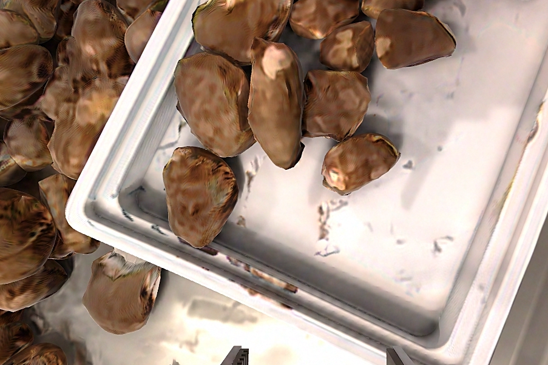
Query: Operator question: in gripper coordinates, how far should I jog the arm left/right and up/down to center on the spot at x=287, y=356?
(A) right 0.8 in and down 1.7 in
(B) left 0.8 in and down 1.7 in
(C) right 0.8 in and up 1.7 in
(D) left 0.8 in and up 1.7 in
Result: B
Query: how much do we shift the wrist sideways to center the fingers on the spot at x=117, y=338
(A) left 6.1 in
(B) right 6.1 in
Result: A
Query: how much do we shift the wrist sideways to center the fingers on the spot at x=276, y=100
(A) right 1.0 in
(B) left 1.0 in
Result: B
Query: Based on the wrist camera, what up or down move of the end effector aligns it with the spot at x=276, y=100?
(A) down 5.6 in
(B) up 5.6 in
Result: B
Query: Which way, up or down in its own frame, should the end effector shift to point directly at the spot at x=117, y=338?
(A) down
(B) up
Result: A
